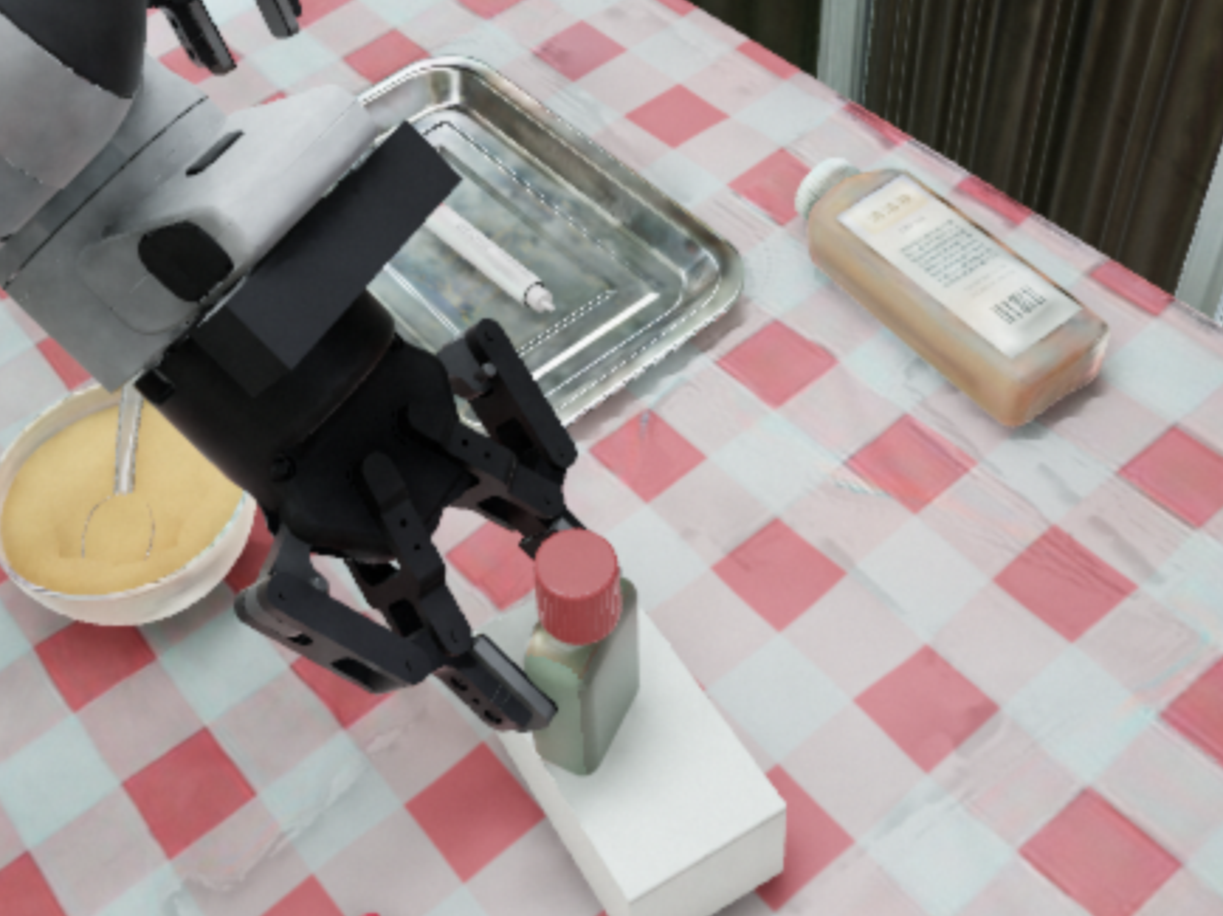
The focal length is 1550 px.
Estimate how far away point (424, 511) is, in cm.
50.0
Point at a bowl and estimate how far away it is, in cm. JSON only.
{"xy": [193, 573], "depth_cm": 62.4}
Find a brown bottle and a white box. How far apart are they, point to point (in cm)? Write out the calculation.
Brown bottle: pixel (945, 317), depth ≈ 68.5 cm
White box: pixel (660, 869), depth ≈ 51.5 cm
Difference across the image ≈ 23.3 cm
Depth difference = 68.5 - 51.5 = 17.0 cm
Distance = sqrt(difference across the image^2 + depth difference^2) = sqrt(23.3^2 + 17.0^2) = 28.8 cm
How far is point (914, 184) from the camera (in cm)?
74.0
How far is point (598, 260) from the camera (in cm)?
77.7
